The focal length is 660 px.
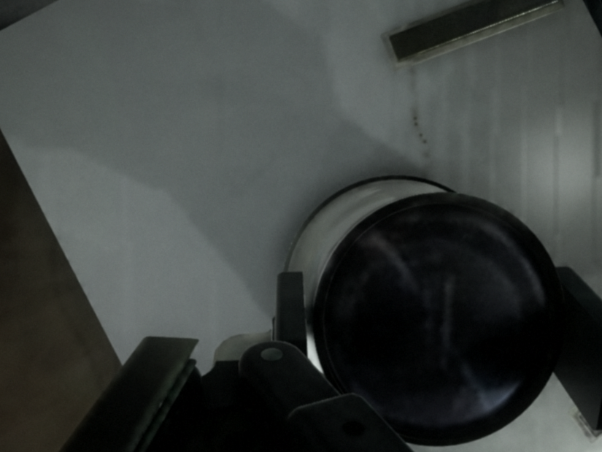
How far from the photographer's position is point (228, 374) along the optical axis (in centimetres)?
12.4

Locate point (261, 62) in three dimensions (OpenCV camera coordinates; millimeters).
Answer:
(-14, -57, 229)

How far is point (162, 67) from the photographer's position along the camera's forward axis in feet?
0.75

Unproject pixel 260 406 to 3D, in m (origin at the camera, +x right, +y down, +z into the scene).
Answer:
(-0.007, 0.030, 0.111)

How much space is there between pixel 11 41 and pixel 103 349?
976mm

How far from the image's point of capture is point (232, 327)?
23.1 centimetres

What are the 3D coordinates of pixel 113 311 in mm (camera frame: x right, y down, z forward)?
(-66, 30, 231)

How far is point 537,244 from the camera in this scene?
0.474ft

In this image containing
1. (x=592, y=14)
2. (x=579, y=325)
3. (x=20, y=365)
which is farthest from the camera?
(x=20, y=365)

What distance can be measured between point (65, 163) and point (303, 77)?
8.9 centimetres

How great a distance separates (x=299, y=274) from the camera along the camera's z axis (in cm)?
15.9

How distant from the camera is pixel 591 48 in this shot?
22.7cm

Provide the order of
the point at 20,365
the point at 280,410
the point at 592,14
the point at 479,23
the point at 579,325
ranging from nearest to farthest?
1. the point at 280,410
2. the point at 579,325
3. the point at 479,23
4. the point at 592,14
5. the point at 20,365

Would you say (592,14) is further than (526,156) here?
Yes

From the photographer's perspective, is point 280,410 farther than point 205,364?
No

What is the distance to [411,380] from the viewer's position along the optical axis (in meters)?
0.15

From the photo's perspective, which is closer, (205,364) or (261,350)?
(261,350)

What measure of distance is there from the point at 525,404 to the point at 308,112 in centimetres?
12.4

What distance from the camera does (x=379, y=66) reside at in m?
0.23

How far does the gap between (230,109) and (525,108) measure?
0.334ft

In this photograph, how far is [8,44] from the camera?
0.755ft

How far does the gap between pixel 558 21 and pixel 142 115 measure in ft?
0.48

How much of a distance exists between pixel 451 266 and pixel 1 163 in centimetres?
98.7
